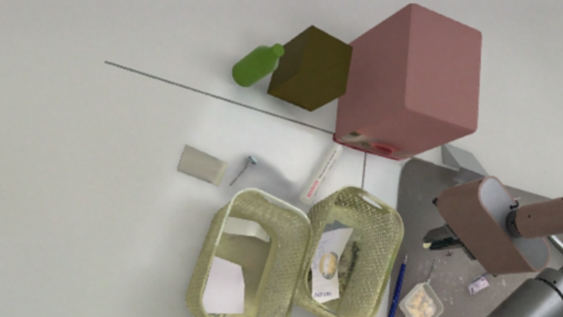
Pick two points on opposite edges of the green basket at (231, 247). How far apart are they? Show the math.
Actual span ≈ 12.9 cm
Edge pixels: (203, 245), (301, 280)
Span in pixels = sqrt((301 - 203)^2 + (280 - 245)^2) = 104 px
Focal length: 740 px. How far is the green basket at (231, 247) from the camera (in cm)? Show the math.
Depth = focal length * actual span / span in pixels = 740 * 12.9 / 104 = 91.8 cm
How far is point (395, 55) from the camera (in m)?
0.963
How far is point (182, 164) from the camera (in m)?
0.933
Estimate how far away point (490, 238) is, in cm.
95.2
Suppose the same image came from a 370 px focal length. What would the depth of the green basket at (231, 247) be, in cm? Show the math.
Depth = focal length * actual span / span in pixels = 370 * 12.9 / 104 = 45.9 cm
